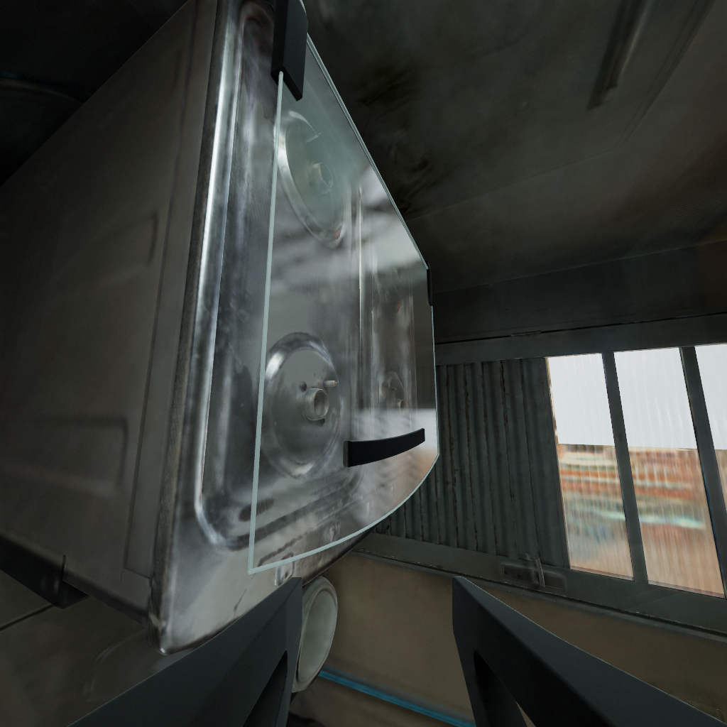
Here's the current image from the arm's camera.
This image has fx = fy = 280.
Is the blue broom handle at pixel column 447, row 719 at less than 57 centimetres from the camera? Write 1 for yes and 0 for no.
0

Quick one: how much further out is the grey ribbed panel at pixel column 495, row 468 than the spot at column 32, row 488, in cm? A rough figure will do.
That's about 72 centimetres.

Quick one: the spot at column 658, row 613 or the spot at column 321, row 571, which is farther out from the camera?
The spot at column 658, row 613 is the farther one.

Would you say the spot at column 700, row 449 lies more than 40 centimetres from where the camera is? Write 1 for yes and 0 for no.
1

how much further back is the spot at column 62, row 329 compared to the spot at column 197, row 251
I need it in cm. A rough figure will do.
The gap is 8 centimetres.

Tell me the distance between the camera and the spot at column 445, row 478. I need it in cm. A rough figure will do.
101 centimetres.

